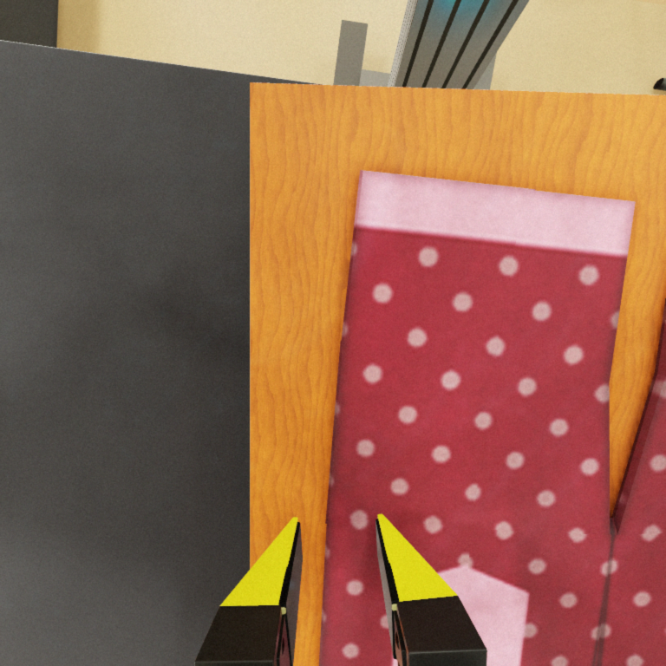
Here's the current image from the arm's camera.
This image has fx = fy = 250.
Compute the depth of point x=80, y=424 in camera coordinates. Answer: about 20.2 centimetres
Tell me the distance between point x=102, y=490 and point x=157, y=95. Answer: about 30.9 centimetres
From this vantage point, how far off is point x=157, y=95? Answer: about 18.0 centimetres
